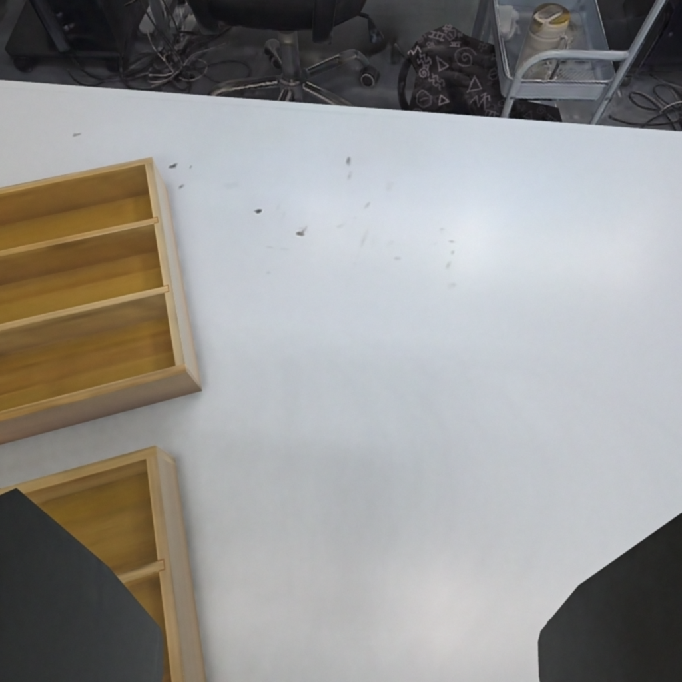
I wonder if point [54, 349] is further away from the camera than point [673, 590].
yes
how far away is point [669, 4] from the camera in this shot
In centimeters, please. A rough figure will do. Spell it out.
one hundred forty-four centimetres
What's the camera depth reading for point [504, 116], in centimeters? A rough figure will do. Spell it out.
one hundred nineteen centimetres
how far away is point [504, 116] from the office chair seen at [275, 18]
In centimeters, please. A rough figure will do. Spell it out.
sixty-one centimetres
depth of the office chair seen at [275, 18] relative to point [196, 360], how much more
In centimeters, please. A rough figure will do. Spell it out.
seventy-four centimetres
Is the separation between point [101, 341] and the camera under 60 centimetres?
yes
In this picture, how far from the camera is point [183, 390], in centimeters? A rough figure will do. Spell it out.
thirty-five centimetres
